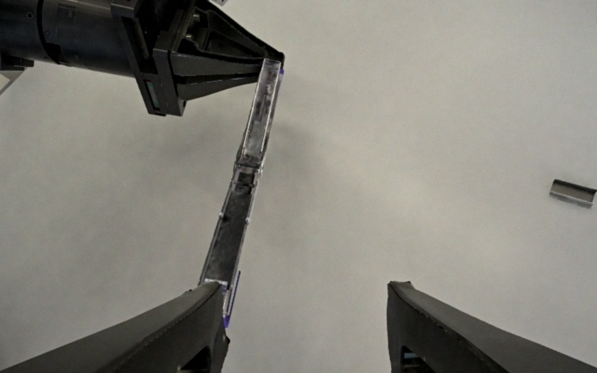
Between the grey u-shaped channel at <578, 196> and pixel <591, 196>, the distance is 0.006 metres.
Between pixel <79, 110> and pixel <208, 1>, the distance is 0.321 metres.
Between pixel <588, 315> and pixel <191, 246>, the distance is 0.270 metres.
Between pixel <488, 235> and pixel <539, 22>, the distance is 0.181 metres.
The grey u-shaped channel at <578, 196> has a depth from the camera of 0.199 metres.
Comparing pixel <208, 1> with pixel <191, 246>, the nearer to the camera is pixel <208, 1>.
